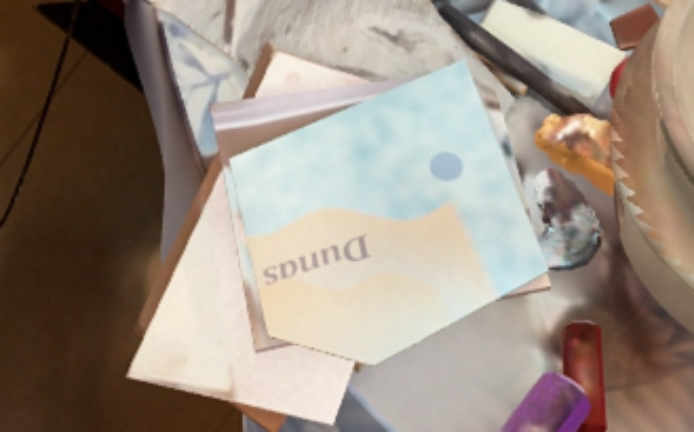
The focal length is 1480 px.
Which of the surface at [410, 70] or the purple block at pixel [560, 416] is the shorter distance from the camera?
purple block at pixel [560, 416]
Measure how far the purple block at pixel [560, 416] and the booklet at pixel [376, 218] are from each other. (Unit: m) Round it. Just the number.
0.16
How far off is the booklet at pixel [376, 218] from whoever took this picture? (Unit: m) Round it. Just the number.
0.88
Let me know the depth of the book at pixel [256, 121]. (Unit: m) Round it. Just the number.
0.92
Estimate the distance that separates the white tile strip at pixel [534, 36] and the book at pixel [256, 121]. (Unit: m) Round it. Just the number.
0.21
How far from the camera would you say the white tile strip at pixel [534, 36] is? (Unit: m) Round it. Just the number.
1.00
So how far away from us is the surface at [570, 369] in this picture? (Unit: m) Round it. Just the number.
0.87
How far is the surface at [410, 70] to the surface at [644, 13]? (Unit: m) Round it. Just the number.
0.17
